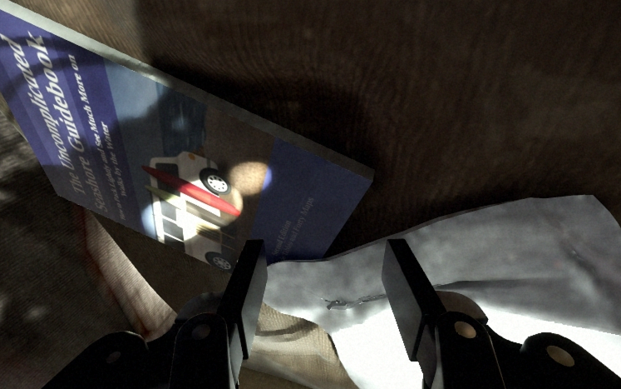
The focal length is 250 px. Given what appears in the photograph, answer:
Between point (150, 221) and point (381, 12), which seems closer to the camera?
point (381, 12)

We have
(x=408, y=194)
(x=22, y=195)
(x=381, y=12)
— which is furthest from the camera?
(x=22, y=195)

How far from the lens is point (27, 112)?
166 mm

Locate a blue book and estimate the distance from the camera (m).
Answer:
(92,141), 0.165 m

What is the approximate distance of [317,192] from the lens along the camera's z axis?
136mm

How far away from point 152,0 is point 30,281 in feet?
1.049

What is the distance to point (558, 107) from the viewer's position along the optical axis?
8.0cm

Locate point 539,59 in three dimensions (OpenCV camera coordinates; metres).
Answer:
(0.068, -0.040, 0.074)

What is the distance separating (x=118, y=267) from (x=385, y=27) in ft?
1.334

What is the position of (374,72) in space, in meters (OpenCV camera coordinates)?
(0.024, -0.046, 0.095)

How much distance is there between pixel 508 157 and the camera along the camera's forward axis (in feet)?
0.313

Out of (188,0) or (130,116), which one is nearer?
(188,0)

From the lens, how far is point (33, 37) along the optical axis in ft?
0.417

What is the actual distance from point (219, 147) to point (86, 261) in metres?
0.290

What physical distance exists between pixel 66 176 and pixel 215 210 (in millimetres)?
134

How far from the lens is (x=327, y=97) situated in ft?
0.459

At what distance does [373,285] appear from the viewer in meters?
0.162

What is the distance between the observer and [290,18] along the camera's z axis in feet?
0.287
